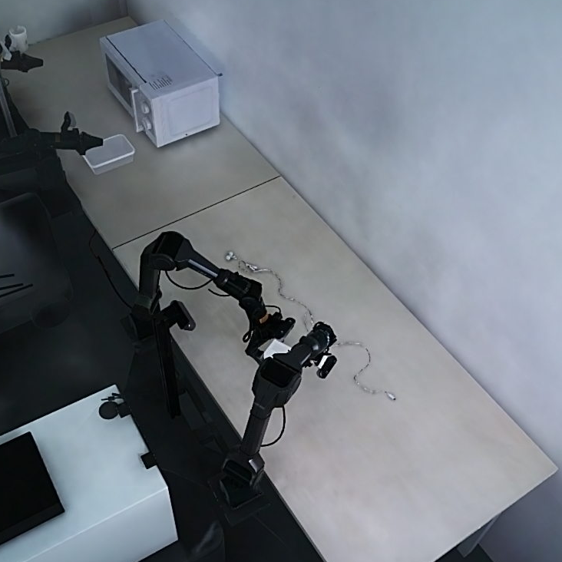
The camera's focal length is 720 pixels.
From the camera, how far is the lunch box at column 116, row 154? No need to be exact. Roughly 267 centimetres.
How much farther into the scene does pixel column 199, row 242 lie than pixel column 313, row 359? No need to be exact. Estimated 49 centimetres.
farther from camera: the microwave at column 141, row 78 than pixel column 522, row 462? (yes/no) Yes
